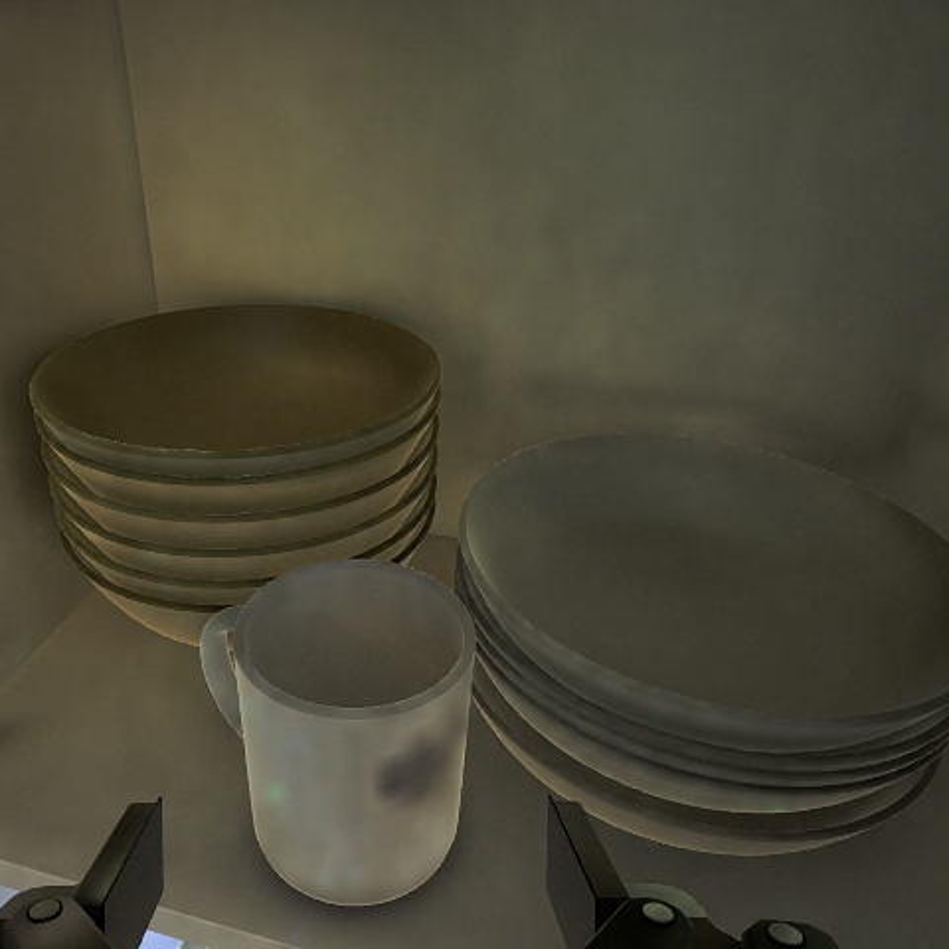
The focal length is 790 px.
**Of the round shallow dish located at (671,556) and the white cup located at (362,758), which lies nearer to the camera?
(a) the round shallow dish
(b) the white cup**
(b)

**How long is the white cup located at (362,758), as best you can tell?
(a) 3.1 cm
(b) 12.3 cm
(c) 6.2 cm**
(b)

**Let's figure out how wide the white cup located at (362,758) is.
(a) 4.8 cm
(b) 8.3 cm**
(b)

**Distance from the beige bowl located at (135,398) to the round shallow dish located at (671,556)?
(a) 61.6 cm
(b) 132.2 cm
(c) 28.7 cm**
(c)

